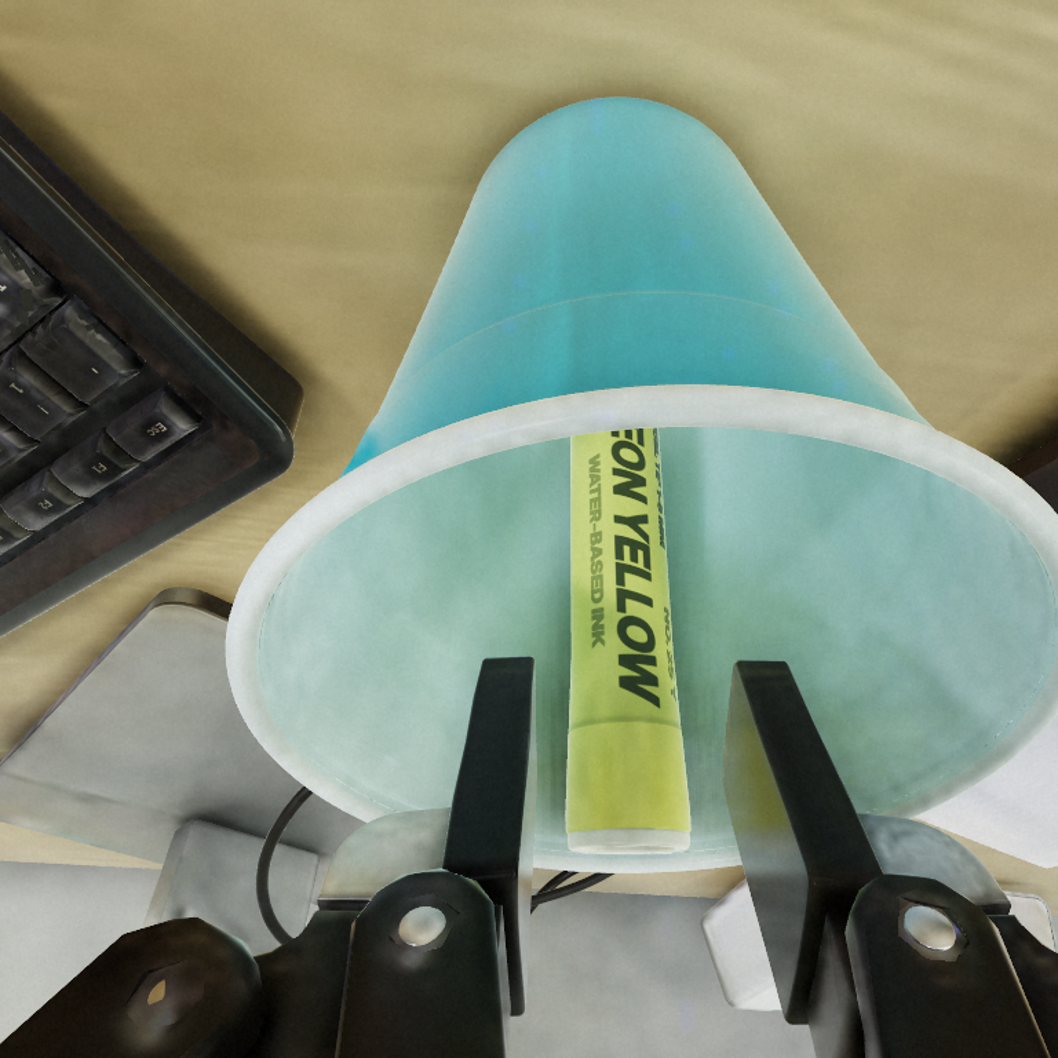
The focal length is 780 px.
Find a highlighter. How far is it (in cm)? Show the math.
Pixel: (613, 751)
Endpoints: (571, 645), (672, 639)
Apparent size = sqrt((672 - 571)**2 + (645 - 639)**2) = 101 px
Actual size ~ 1.6 cm
Depth = focal length * actual size / apparent size = 780 * 1.6 / 101 = 12.4 cm
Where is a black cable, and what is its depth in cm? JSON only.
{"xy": [265, 867], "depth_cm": 30.2}
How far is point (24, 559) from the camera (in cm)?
21.1
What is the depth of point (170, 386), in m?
0.172
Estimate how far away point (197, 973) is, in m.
0.060
